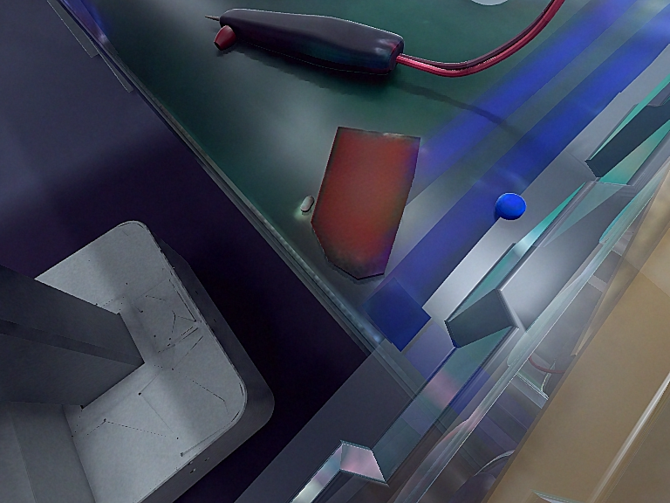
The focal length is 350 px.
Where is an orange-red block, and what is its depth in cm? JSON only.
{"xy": [364, 168], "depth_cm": 15.7}
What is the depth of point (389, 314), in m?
0.13
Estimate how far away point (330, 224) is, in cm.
14.6
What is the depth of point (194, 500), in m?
0.75
